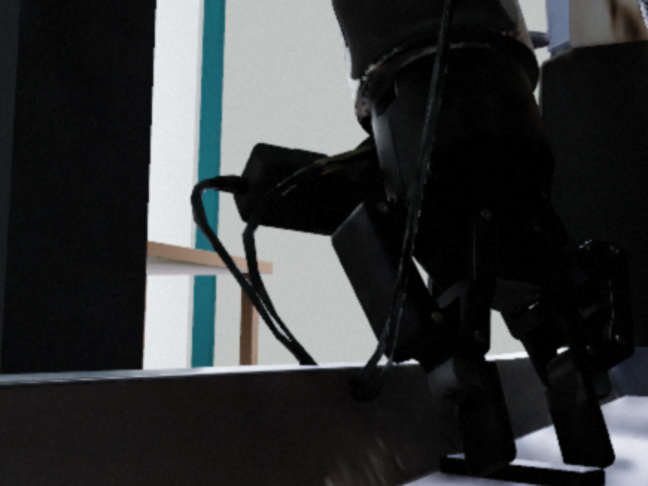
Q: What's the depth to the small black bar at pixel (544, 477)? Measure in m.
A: Approximately 0.337 metres.
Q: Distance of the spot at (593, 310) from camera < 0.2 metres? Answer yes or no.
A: No.
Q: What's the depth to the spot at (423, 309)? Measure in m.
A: Approximately 0.339 metres.
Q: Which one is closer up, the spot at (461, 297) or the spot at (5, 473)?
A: The spot at (5, 473).
